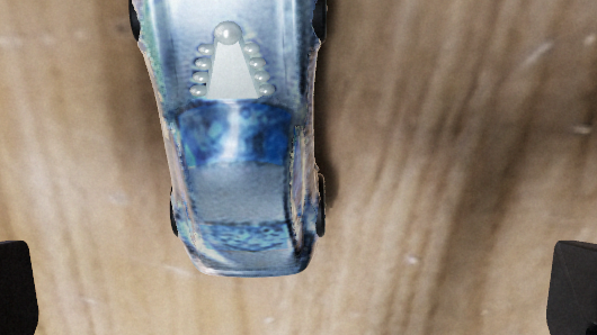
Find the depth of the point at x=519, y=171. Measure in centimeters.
About 15.0 cm.
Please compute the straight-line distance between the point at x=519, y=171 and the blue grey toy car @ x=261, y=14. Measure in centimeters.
About 7.3 cm.
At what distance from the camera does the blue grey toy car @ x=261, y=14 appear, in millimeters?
Estimated at 111 mm.
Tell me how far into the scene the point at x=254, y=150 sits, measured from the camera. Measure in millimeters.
Roughly 123 mm.
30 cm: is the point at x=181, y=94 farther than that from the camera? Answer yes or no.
No.
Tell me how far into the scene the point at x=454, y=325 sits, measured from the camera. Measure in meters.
Close to 0.186 m.
